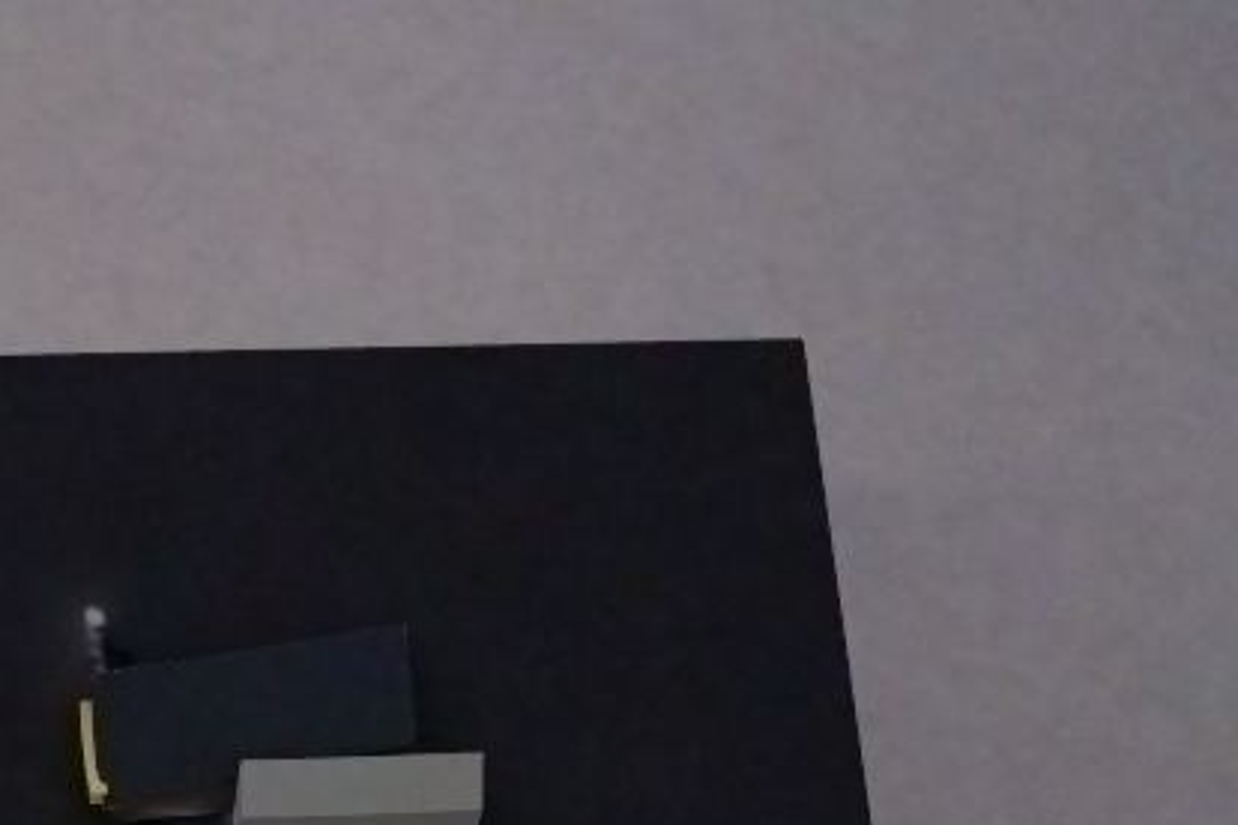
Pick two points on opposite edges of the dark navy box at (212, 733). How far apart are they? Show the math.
Physical size ~ 22.2 cm
Edge pixels: (83, 756), (412, 700)
Size in pixels = sqrt((412 - 83)**2 + (756 - 700)**2) = 334 px
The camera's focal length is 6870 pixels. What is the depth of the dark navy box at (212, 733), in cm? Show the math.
Distance from the camera = focal length * physical size / size in pixels = 6870 * 22.2 / 334 = 456.6 cm
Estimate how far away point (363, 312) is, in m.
5.523
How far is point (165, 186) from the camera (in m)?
5.560
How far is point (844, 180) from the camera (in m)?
5.623
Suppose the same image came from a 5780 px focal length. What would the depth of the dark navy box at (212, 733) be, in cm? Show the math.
Distance from the camera = focal length * physical size / size in pixels = 5780 * 22.2 / 334 = 384.2 cm
